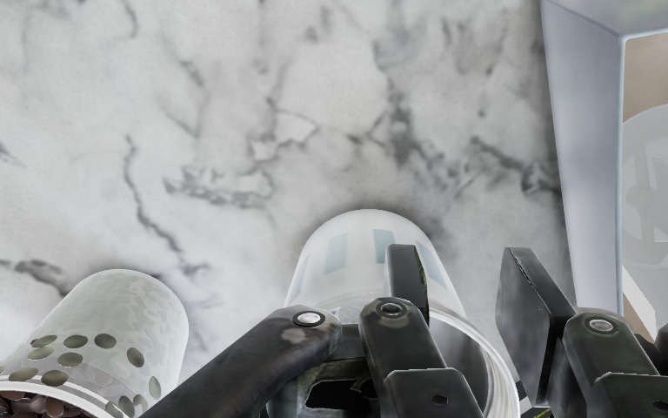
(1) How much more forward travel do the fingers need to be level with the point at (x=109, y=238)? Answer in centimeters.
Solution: 15.9 cm.
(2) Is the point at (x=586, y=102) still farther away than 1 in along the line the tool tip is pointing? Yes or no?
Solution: Yes.
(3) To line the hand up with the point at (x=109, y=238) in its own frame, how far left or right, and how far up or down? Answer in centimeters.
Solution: 14.4 cm left, 5.6 cm down.
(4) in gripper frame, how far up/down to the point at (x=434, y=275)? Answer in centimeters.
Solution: 4.2 cm down.
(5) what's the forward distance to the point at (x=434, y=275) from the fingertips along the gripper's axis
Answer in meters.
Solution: 0.088 m.
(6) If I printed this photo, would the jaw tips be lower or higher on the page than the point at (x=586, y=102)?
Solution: Lower.
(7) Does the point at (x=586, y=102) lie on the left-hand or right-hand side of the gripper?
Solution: Right.
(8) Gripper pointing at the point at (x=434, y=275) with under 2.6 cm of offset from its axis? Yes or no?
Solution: No.
